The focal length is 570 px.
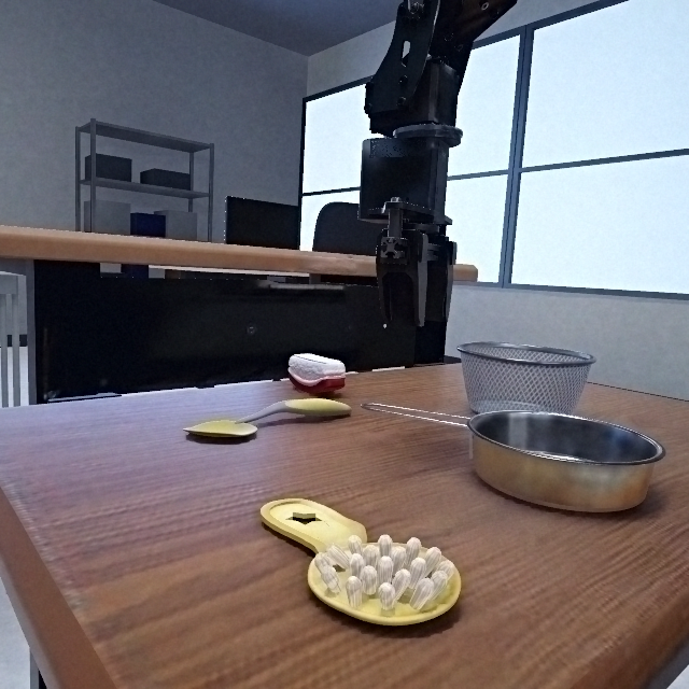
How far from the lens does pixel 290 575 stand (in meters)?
0.210

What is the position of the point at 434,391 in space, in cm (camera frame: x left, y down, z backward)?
(-9.0, 4.7, -56.5)

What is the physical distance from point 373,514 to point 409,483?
0.155ft

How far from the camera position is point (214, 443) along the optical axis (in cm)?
36.2

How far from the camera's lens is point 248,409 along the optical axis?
45.1cm

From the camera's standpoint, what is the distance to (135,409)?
43.2cm

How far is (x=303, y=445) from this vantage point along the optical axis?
368 mm

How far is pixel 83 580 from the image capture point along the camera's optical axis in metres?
0.199

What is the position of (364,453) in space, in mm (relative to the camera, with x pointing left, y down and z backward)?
(-13, 69, -357)

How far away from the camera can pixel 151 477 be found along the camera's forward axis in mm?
298

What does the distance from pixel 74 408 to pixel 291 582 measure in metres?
0.289

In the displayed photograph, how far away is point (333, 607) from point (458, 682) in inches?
1.76

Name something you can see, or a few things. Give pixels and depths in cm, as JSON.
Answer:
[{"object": "yellow hairbrush", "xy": [381, 590], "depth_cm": 17.6}, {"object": "metal pan", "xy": [576, 481], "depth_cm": 27.5}]

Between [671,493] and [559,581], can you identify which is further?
[671,493]

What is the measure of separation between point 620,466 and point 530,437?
95mm

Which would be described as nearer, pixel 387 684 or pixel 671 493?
pixel 387 684

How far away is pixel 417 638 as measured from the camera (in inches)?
7.00

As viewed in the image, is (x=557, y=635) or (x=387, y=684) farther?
(x=557, y=635)
